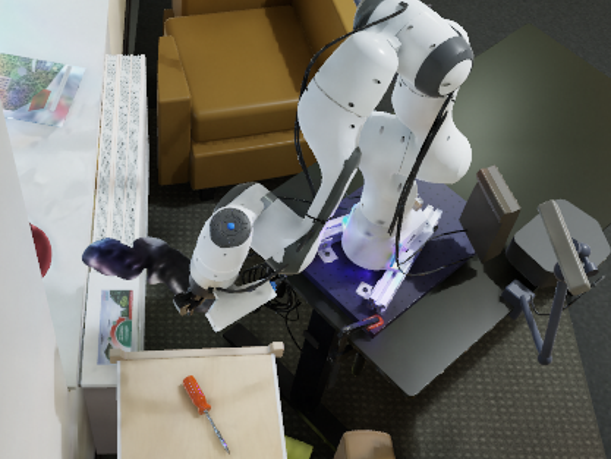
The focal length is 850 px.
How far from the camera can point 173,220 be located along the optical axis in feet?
9.636

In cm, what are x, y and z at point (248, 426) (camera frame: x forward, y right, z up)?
(178.2, -12.1, -41.5)

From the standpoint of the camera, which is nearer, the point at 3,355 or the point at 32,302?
the point at 3,355

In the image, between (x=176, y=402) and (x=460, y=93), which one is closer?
(x=176, y=402)

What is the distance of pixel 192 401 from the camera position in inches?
70.15

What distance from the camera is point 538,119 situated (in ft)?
7.824

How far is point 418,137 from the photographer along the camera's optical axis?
1604mm

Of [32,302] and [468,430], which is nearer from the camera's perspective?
[32,302]

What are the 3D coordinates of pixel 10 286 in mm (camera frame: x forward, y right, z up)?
(1106, -392, -76)

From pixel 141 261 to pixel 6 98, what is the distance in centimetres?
71.4

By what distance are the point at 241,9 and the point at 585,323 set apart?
62.53 inches

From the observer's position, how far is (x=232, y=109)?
8.831ft

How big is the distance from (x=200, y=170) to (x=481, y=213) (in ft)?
3.809

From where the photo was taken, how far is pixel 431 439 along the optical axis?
258.0 cm

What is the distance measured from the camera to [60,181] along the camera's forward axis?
199.3cm

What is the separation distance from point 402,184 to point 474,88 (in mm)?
766

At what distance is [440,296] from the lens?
1992 mm
